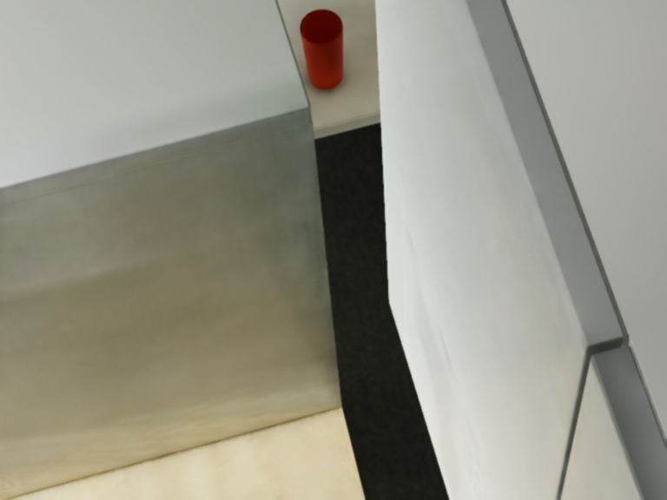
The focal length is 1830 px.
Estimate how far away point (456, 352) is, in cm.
126.0
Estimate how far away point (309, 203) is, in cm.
163.4
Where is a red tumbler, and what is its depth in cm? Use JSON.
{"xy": [328, 39], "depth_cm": 246.5}
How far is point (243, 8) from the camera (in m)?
1.53
